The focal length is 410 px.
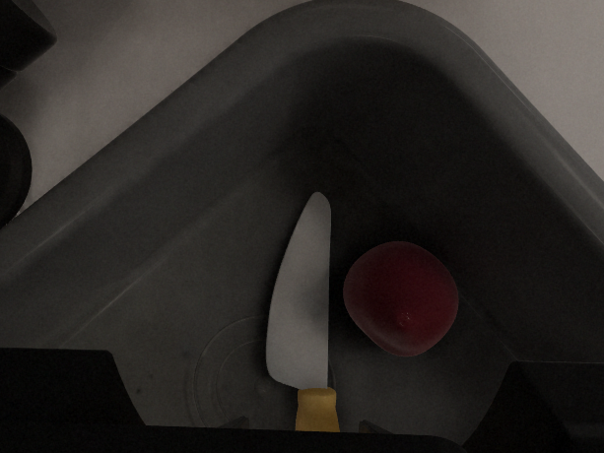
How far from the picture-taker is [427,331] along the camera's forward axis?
131 mm

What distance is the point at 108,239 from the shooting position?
12.6 centimetres

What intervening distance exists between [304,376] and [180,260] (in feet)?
0.226

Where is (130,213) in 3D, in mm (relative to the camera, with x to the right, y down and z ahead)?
(-51, -4, 120)

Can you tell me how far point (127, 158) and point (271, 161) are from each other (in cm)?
7.5

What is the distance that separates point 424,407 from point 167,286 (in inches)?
4.53

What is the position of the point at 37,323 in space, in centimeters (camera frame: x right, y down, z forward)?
(-9.4, 3.4, 14.3)

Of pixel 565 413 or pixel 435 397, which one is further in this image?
pixel 435 397

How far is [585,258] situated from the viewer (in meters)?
0.108

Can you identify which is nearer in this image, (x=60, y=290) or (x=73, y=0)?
(x=73, y=0)

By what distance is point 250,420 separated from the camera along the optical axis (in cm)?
16.8

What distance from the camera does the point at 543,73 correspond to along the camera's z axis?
0.108 m

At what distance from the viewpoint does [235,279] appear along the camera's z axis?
0.560 feet

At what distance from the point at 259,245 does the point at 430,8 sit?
103 mm

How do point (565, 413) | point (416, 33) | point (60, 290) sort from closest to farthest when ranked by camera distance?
point (565, 413), point (416, 33), point (60, 290)

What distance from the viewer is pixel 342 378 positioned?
6.63 inches

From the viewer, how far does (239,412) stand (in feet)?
0.553
